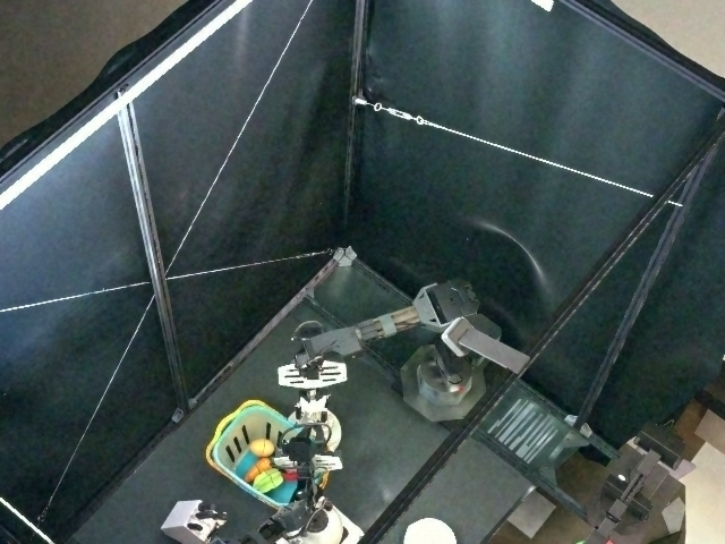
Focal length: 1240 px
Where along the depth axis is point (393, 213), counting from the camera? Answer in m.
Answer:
2.92
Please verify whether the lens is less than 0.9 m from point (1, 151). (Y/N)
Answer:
N.
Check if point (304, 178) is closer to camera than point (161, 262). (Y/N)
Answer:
N.
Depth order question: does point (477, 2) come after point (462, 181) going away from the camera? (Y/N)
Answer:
N.
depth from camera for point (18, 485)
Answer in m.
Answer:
2.50
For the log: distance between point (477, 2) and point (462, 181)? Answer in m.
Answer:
0.51
